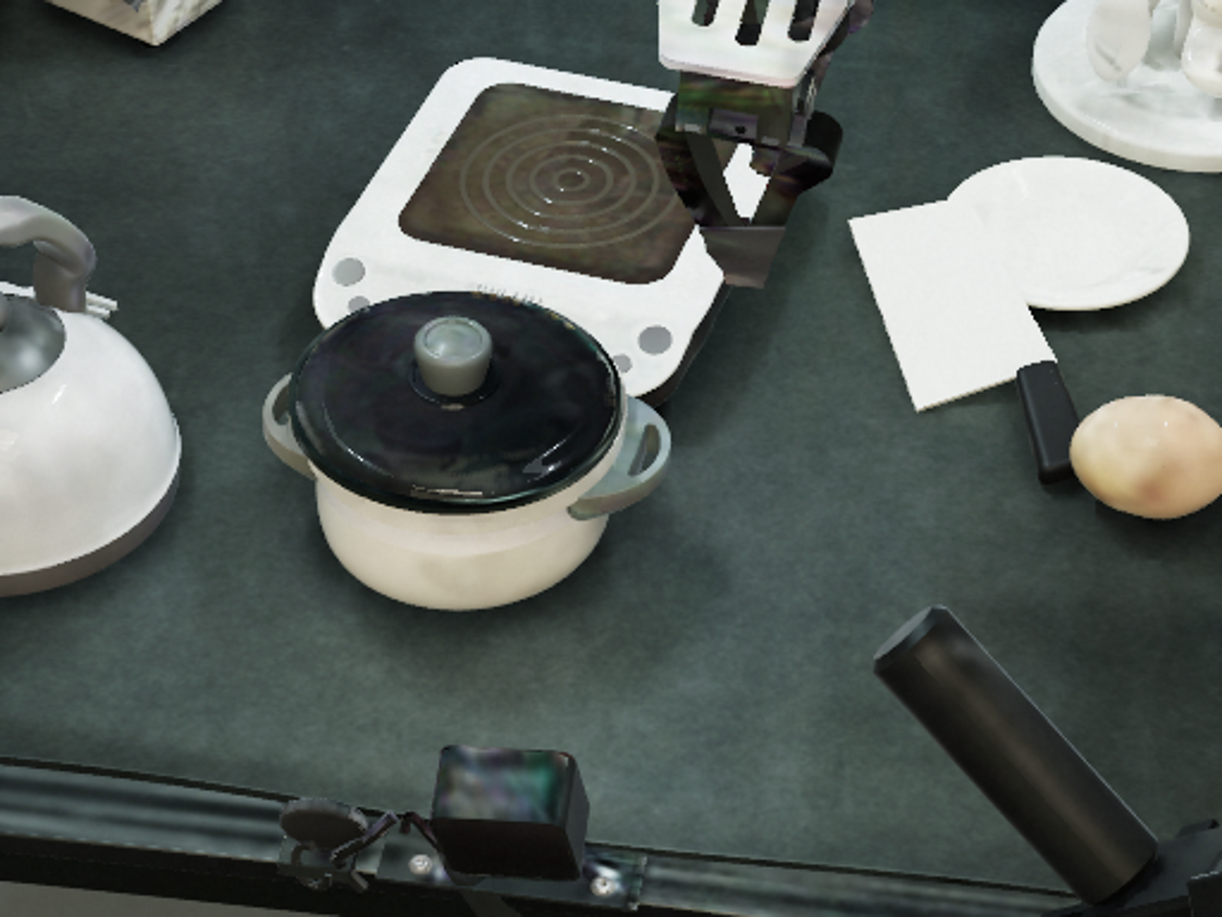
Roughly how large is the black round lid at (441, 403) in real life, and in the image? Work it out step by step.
Actual size ≈ 11.9 cm
Edges: (286, 403), (622, 403)
Size in the image = 622 - 286 = 336 px
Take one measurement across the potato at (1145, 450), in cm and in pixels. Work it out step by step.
Actual size ≈ 4.4 cm
Edges: (1145, 396), (1145, 518)
Size in the image = 518 - 396 = 122 px
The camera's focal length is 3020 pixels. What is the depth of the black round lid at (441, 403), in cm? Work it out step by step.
Depth = focal length * actual size / size in the image = 3020 * 11.9 / 336 = 107.0 cm
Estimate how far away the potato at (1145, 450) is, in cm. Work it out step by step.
Depth = focal length * actual size / size in the image = 3020 * 4.4 / 122 = 108.9 cm
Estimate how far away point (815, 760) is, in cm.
102.9
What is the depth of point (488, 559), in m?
1.059
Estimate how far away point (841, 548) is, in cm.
110.7
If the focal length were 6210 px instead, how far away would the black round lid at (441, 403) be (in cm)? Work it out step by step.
Depth = focal length * actual size / size in the image = 6210 * 11.9 / 336 = 219.9 cm
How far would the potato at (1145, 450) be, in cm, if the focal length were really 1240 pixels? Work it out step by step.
Depth = focal length * actual size / size in the image = 1240 * 4.4 / 122 = 44.7 cm
